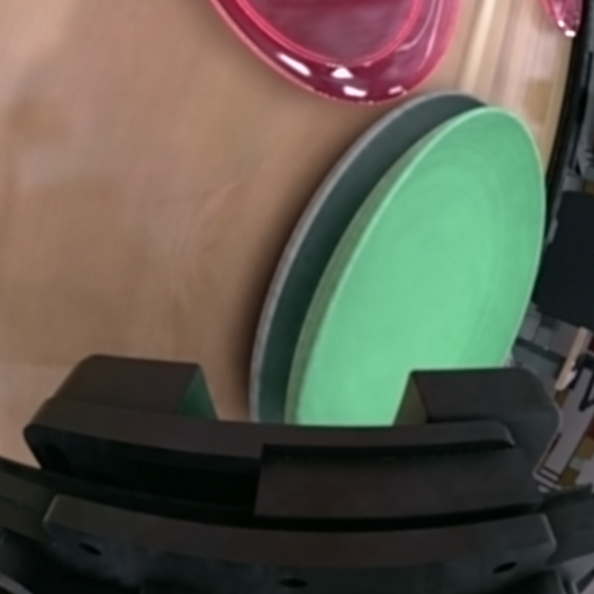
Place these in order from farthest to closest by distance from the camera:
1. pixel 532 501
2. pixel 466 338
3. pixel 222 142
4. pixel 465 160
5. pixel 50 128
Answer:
pixel 466 338 > pixel 465 160 > pixel 222 142 > pixel 50 128 > pixel 532 501

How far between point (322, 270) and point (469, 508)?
146 mm

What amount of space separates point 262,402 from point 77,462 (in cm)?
13.4

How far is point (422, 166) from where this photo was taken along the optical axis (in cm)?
17.5

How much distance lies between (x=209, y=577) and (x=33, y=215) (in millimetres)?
105

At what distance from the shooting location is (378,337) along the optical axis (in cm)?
22.2

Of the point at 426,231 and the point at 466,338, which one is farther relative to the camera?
the point at 466,338

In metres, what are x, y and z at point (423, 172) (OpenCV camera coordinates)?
(0.061, -0.060, 0.180)

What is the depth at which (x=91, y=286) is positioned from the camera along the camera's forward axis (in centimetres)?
11.5

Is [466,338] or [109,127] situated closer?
[109,127]

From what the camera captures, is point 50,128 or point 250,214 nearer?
point 50,128

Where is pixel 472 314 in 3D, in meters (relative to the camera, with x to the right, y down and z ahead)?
(0.139, 0.015, 0.297)

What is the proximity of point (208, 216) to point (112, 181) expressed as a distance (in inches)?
1.45

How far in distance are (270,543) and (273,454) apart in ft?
0.04

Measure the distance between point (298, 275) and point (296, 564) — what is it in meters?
0.14

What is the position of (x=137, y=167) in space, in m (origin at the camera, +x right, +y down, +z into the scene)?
(-0.049, -0.039, 0.111)

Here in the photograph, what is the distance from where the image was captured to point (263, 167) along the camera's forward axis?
141 millimetres

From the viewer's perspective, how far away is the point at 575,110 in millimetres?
327

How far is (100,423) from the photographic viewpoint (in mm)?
41

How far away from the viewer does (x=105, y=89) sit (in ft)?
0.31

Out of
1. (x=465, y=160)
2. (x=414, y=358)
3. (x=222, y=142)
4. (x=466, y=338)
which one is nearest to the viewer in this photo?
(x=222, y=142)

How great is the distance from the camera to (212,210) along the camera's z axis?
13.4 cm

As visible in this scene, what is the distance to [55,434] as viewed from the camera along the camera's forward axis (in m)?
0.04
